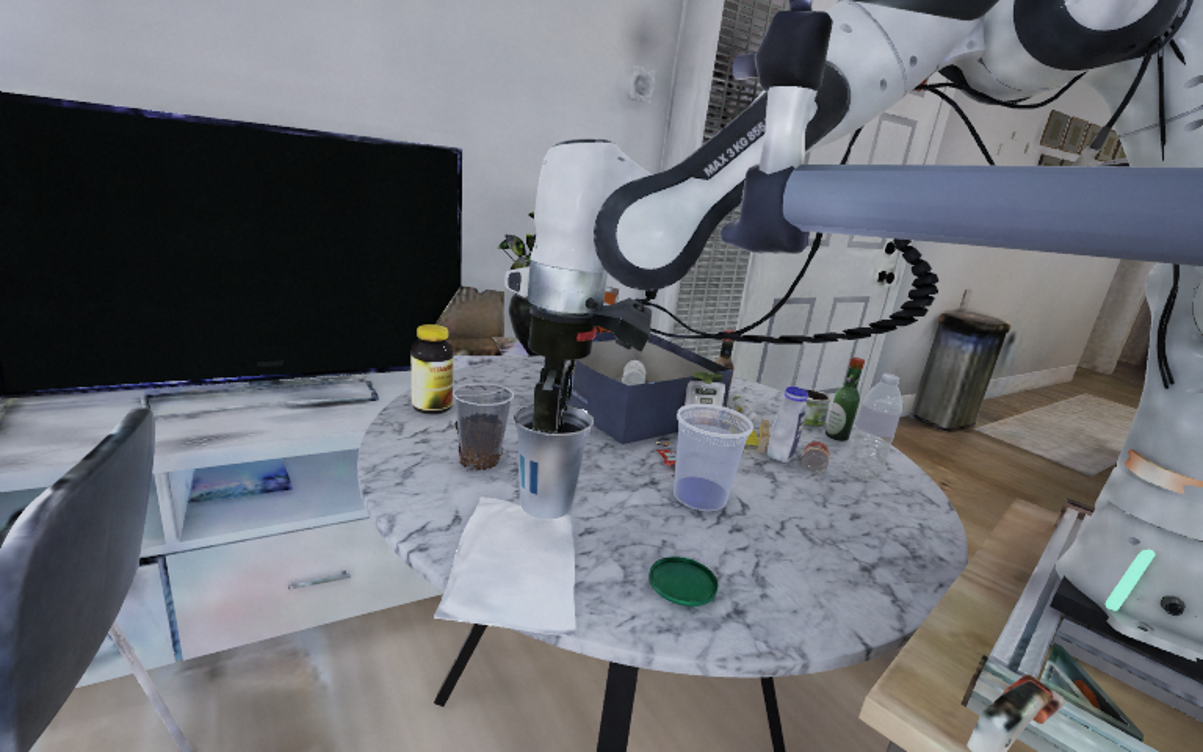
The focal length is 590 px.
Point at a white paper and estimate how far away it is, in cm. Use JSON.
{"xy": [508, 585], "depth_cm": 70.5}
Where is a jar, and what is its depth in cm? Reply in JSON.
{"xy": [434, 381], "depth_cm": 110.4}
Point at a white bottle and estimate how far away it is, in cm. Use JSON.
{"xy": [785, 451], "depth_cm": 109.5}
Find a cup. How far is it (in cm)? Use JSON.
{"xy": [545, 458], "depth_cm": 69.5}
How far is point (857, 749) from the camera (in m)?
1.41
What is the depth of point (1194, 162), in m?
0.51
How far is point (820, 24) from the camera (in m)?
0.24
